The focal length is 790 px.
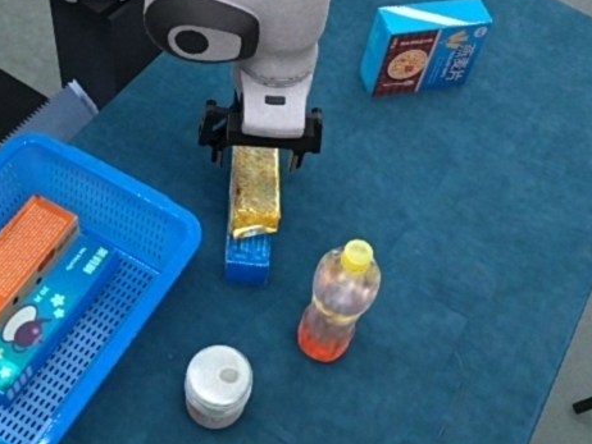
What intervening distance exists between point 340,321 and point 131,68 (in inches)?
27.58

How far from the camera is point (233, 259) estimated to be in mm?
962

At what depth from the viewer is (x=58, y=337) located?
90.6 centimetres

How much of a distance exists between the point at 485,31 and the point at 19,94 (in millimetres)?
1128

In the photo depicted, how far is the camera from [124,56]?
1315 millimetres

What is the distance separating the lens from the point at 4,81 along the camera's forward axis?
1812 millimetres

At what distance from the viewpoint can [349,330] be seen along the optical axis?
2.992ft

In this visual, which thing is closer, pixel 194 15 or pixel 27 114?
pixel 194 15

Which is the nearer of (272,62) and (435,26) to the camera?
(272,62)

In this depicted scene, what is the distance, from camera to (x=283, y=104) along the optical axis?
799 millimetres

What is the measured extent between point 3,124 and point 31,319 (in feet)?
3.222

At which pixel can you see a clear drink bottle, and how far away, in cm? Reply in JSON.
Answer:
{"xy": [349, 291], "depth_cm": 81.4}

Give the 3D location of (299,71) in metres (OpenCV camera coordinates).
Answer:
(0.003, -0.154, 0.794)

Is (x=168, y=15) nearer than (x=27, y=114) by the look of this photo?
Yes

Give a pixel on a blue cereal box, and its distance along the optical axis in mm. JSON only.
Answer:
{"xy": [451, 28], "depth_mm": 1116}

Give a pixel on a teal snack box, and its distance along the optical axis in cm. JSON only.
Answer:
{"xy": [31, 342], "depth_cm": 88.1}

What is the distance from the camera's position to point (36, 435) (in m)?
0.869

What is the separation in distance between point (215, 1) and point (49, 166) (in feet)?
1.216

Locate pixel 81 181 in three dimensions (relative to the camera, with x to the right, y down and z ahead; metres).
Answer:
(-0.263, -0.050, 0.958)

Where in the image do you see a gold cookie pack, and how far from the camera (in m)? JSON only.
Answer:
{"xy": [260, 205], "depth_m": 0.961}

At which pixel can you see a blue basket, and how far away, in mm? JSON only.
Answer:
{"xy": [181, 238], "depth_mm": 932}

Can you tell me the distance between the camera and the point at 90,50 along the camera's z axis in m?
1.314
